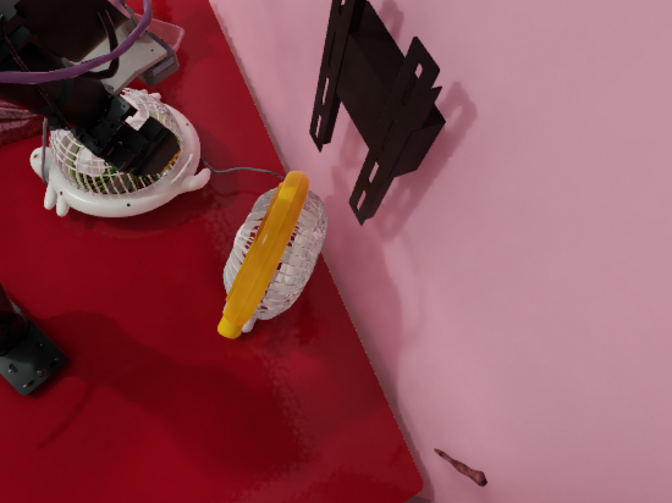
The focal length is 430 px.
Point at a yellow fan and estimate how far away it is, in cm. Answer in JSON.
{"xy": [244, 281], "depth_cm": 53.0}
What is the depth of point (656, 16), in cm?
20.6
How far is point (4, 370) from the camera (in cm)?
61.8
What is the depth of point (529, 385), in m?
0.381
